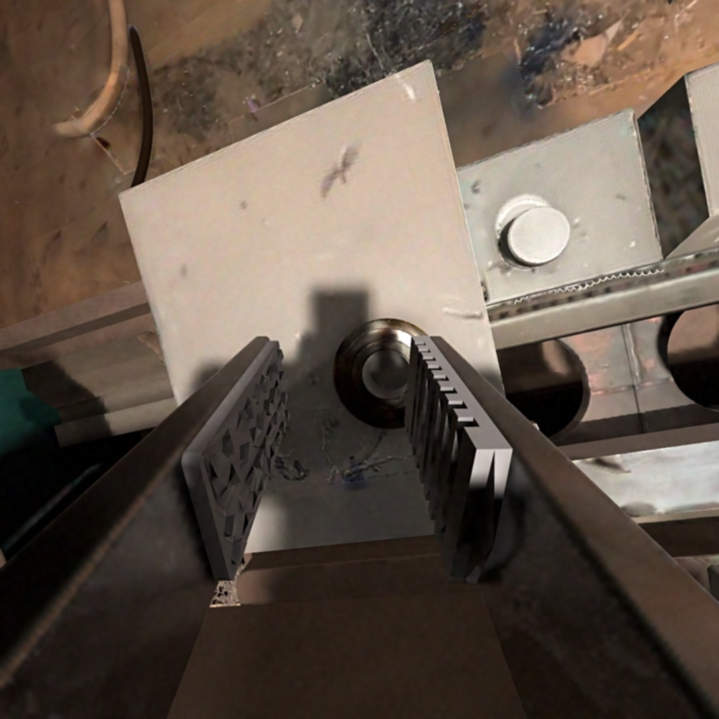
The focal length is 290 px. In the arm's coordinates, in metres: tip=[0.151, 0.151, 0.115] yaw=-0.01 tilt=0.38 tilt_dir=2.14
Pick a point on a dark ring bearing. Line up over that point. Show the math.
Dark ring bearing: at (356, 385)
Where the gripper would land: (384, 355)
Error right in the image: about -0.010 m
Error up in the image: about -0.012 m
Image right, in the arm's axes = (cos(yaw), sin(yaw)) = (cos(-0.01), sin(-0.01)) = (1.000, -0.010)
Image up, in the arm's axes = (-sin(yaw), cos(yaw)) = (0.010, 1.000)
Move = error right * image right + error up * image up = -0.010 * (1.000, -0.010) + (-0.012) * (0.010, 1.000) = (-0.010, -0.012) m
Goal = tip + move = (0.151, 0.151) + (-0.010, -0.012) = (0.141, 0.139) m
Distance to move = sqrt((-0.010)^2 + (-0.012)^2) = 0.016 m
Lined up to begin with (within 0.02 m)? 0.016 < 0.02, so yes
